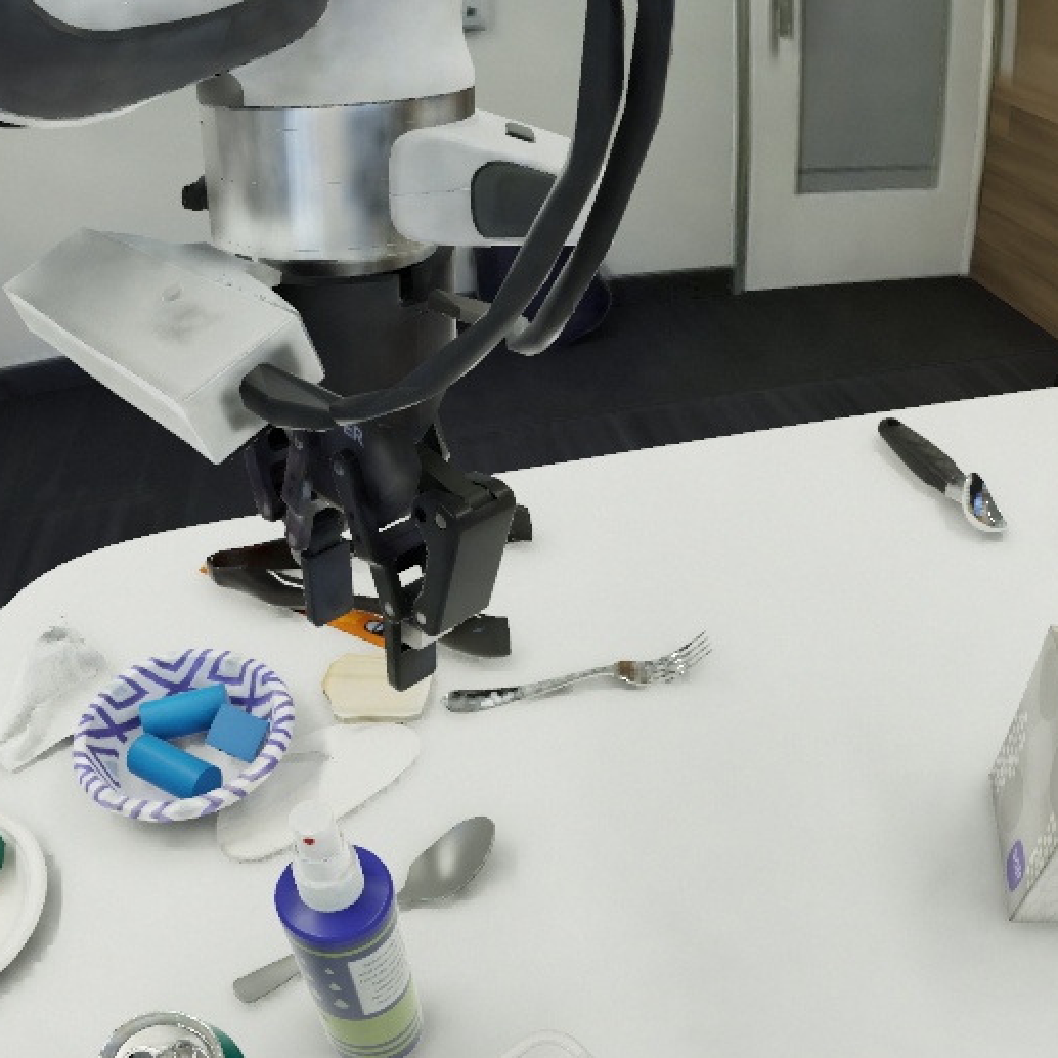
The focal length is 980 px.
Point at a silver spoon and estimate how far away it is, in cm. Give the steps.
Pixel: (469, 846)
Edge pixels: (405, 902), (495, 824)
Size in pixels = √((495 - 405)² + (902 - 824)²) = 119 px
Real size ≈ 6.8 cm
Distance = focal length · real size / size in pixels = 980 · 6.8 / 119 = 56.0 cm
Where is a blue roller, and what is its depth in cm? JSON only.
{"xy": [183, 776], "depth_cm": 58.7}
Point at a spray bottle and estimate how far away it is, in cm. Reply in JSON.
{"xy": [355, 944], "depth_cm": 37.4}
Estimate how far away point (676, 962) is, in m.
0.485
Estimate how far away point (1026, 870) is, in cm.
45.6
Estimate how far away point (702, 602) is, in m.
0.721
